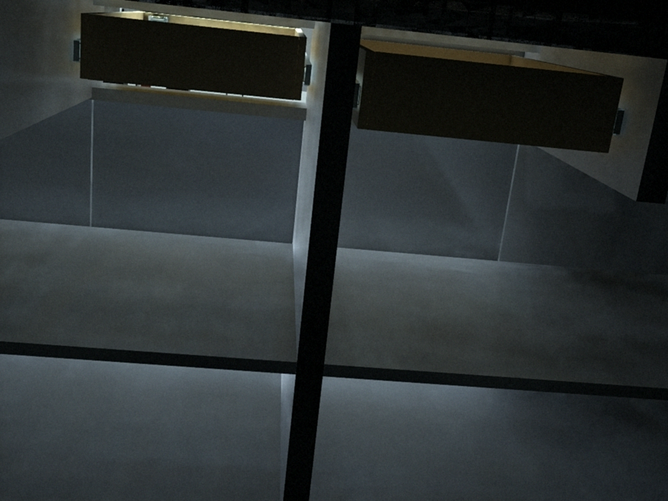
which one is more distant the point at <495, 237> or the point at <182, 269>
the point at <495, 237>
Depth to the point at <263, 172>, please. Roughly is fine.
154cm
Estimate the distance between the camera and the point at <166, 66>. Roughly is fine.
124cm
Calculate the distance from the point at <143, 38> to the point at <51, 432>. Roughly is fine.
66cm
